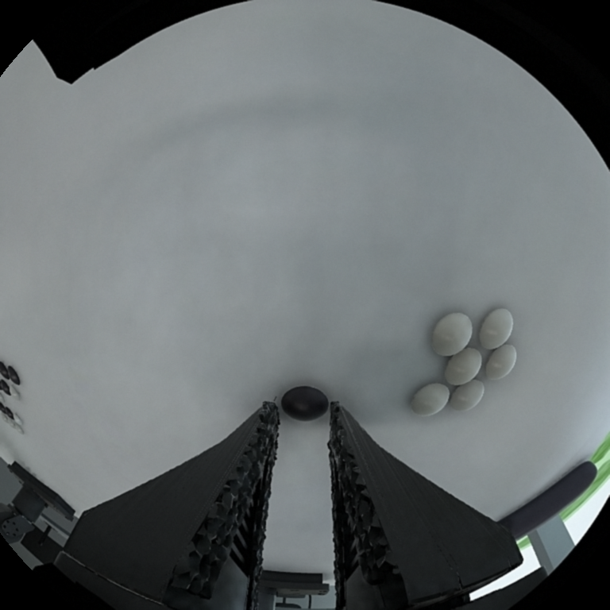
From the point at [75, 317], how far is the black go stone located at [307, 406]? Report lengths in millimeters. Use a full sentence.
The actual distance between the point at [75, 317] and the black go stone located at [307, 406] is close to 113 millimeters.
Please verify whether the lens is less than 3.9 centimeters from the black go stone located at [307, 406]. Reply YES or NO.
NO
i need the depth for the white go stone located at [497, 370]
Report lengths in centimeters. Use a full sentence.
The z-distance from the camera to the white go stone located at [497, 370] is 8.5 centimeters.
